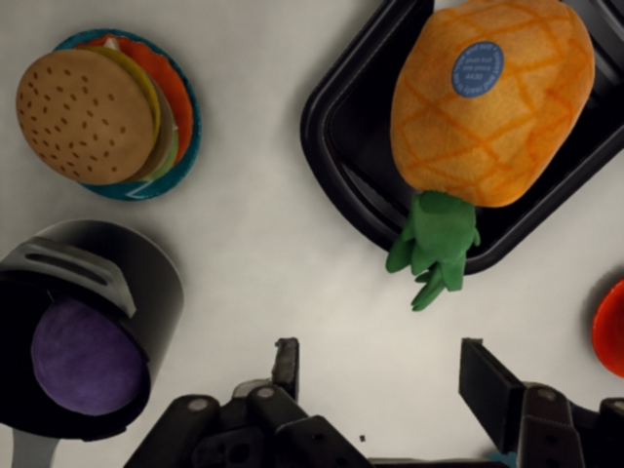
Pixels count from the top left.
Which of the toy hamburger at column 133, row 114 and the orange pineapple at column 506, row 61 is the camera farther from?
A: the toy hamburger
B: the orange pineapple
A: the toy hamburger
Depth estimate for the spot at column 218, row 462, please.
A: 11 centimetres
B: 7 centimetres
A: 11 centimetres
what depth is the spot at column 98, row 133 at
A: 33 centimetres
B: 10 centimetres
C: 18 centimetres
C: 18 centimetres
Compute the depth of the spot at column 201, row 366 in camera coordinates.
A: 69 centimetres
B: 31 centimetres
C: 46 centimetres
B: 31 centimetres
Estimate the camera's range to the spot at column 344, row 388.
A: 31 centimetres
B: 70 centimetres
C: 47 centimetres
A: 31 centimetres
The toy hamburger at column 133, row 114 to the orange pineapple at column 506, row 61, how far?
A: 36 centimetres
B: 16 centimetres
B: 16 centimetres
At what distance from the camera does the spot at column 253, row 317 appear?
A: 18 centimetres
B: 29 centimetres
B: 29 centimetres
